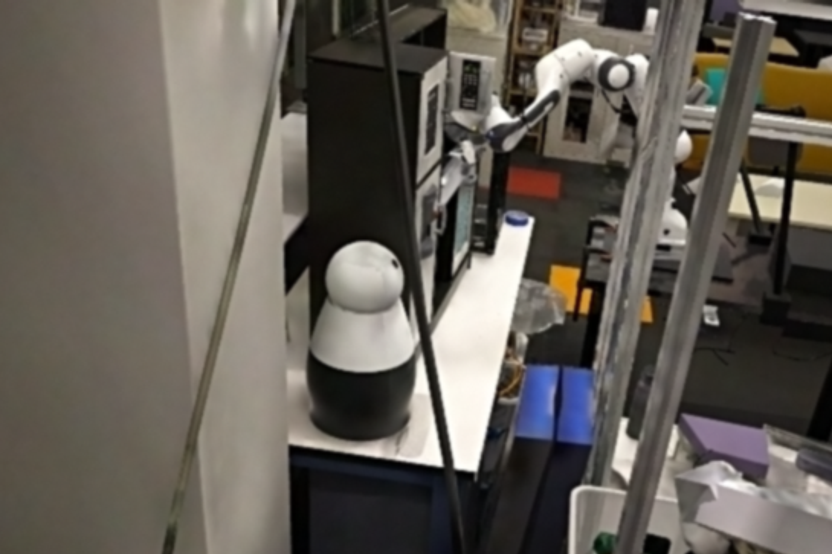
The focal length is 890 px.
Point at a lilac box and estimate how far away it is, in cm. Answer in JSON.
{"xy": [742, 455], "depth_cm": 254.4}
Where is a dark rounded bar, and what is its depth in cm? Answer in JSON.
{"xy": [826, 470], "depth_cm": 261.4}
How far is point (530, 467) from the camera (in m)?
2.218
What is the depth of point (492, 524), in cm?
232.7
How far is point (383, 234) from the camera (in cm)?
232.8
